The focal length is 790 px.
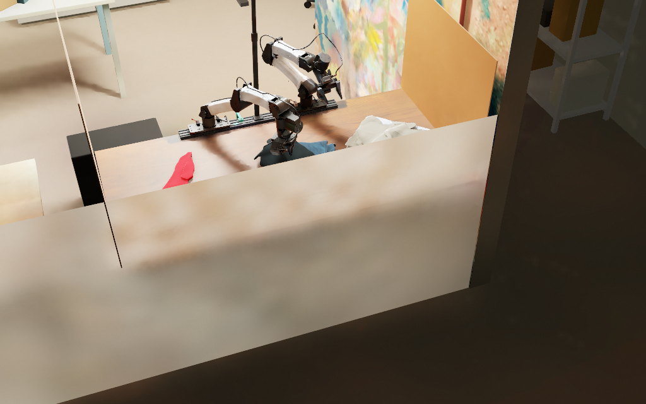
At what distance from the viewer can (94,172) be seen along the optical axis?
432.8 cm

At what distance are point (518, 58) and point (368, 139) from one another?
2.785ft

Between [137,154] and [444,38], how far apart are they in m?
1.525

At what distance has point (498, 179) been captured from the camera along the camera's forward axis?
3.638 m

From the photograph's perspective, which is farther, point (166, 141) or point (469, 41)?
point (166, 141)

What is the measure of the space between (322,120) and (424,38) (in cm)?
63.9

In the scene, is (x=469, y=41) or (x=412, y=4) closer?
(x=469, y=41)

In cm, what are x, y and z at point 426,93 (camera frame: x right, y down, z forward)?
(50.8, -53.6, 390.1)

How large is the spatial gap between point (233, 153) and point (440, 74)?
1040mm

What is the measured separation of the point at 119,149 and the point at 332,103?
3.530 feet

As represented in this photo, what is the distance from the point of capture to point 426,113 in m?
3.952

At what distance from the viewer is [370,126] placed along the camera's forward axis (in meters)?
3.838

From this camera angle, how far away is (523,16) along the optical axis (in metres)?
3.090

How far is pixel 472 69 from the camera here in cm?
340.7

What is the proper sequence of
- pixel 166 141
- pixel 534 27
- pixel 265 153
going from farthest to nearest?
1. pixel 166 141
2. pixel 265 153
3. pixel 534 27

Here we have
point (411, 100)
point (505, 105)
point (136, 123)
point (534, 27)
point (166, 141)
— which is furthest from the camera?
point (136, 123)

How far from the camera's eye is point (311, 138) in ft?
12.587

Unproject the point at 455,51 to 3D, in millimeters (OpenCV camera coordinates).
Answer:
(588, -669, 3522)

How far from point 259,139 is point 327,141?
342 millimetres

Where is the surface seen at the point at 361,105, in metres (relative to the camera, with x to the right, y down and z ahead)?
(0.198, -0.495, 4.052)

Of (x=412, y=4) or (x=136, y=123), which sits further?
(x=136, y=123)

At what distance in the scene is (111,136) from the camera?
14.314 feet

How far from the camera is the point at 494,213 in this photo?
3.784 m
